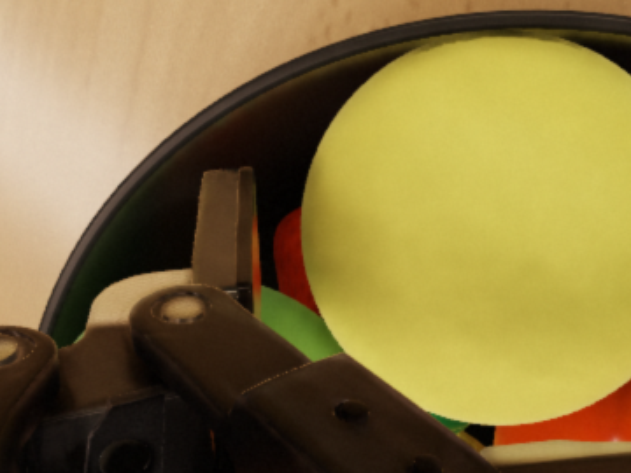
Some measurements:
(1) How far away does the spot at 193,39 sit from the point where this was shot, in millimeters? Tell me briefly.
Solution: 219 millimeters or so.
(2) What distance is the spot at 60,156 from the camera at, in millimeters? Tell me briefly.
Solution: The camera is 234 millimeters from the spot at 60,156.
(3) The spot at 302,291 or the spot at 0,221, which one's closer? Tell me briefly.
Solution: The closer one is the spot at 302,291.
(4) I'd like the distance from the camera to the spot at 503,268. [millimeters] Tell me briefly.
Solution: The depth is 129 millimeters.
